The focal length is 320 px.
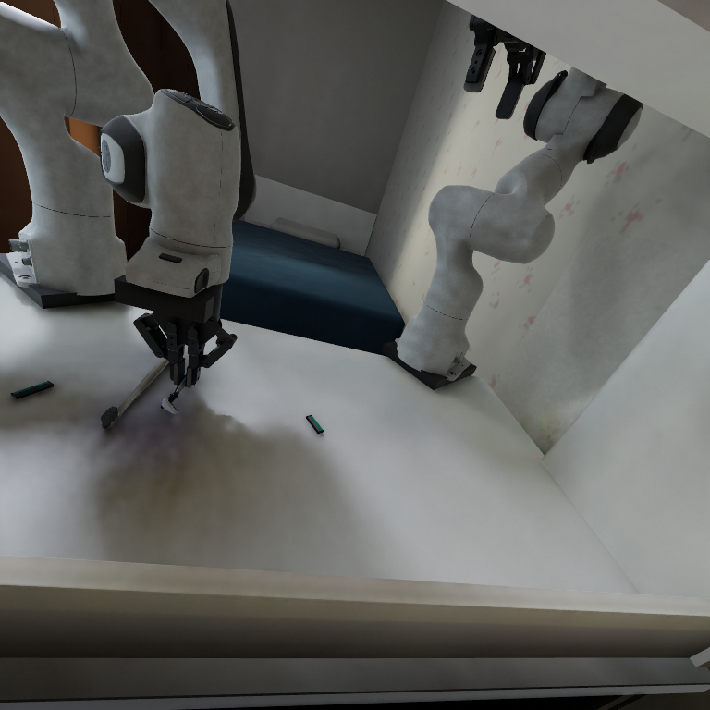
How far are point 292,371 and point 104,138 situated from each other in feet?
1.346

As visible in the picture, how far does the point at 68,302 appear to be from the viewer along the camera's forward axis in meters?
0.578

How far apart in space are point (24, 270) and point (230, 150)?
554 millimetres

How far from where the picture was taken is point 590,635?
29.5cm

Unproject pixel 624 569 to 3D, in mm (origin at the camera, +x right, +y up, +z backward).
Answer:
(371, -296, -437)

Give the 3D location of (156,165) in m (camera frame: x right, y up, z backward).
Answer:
(-0.194, 0.186, -0.311)

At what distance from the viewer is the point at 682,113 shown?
31.4 cm

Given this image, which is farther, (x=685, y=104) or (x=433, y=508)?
(x=433, y=508)

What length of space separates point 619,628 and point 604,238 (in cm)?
75.0

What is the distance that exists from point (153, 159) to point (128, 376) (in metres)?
0.311

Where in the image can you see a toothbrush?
[108, 420]

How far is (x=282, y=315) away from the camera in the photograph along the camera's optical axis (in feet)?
5.380

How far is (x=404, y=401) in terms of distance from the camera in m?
0.643

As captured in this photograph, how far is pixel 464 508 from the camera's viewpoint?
44.8cm

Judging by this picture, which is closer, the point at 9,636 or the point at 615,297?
the point at 9,636

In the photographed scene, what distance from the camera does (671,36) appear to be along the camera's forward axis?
0.738 feet

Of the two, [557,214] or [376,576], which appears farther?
[557,214]

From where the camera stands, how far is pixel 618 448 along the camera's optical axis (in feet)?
1.580
